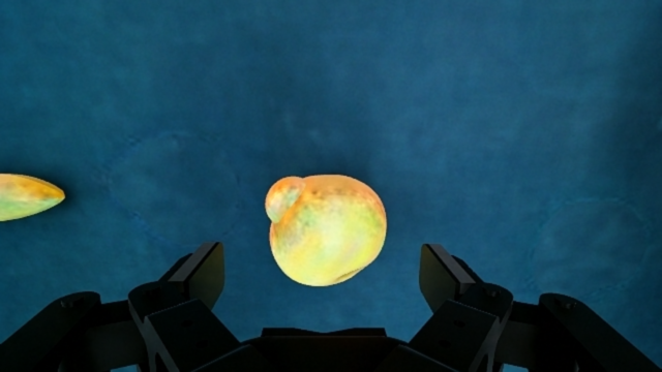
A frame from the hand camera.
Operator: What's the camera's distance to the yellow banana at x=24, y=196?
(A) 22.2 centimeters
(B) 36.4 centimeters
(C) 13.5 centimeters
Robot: A
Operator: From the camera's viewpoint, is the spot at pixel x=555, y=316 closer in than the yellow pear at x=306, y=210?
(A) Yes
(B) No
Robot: A
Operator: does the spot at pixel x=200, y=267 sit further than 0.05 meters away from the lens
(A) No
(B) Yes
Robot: B
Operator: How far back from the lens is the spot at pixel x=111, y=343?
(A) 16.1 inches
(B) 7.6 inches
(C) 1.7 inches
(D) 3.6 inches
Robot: D
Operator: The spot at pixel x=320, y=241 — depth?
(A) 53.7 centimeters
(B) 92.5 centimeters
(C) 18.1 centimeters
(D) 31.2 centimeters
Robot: C
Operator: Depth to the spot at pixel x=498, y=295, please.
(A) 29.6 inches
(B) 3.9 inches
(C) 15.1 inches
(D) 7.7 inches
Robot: B
